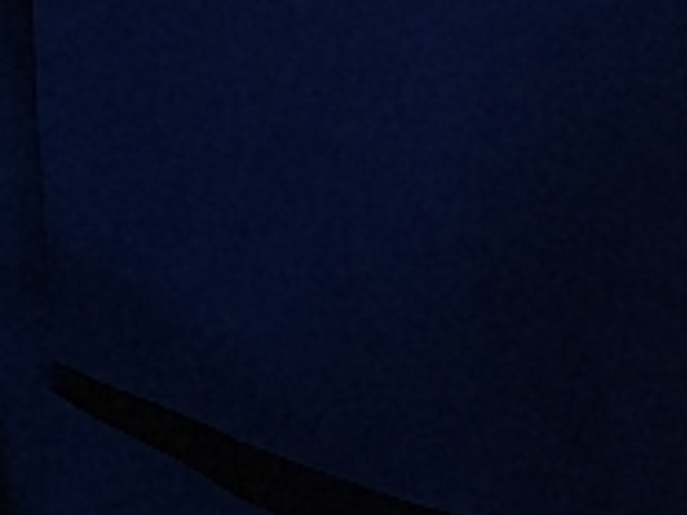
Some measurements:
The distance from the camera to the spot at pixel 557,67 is 8.2 cm.
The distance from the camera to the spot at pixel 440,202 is 8.3 cm.
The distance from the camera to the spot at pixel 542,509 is 8.6 cm.
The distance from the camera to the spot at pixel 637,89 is 8.4 cm.
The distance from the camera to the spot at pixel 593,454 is 8.7 cm.
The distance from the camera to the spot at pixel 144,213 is 9.6 cm.
